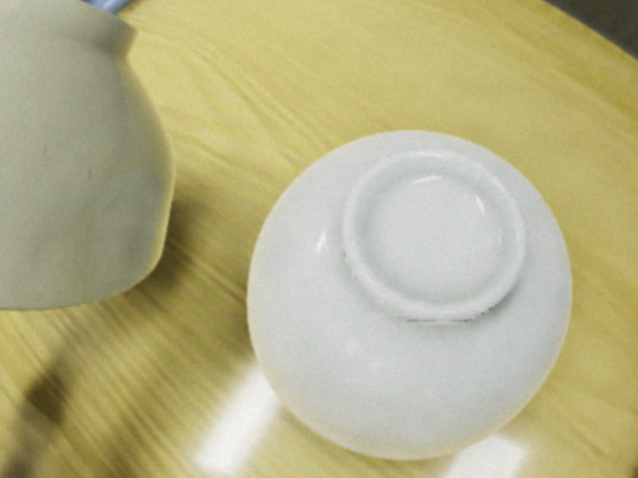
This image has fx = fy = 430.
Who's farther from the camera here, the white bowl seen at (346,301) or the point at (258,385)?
the point at (258,385)
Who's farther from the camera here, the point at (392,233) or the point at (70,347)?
the point at (70,347)
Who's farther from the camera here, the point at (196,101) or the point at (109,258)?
the point at (196,101)
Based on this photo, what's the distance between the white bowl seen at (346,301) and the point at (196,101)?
16.2 centimetres
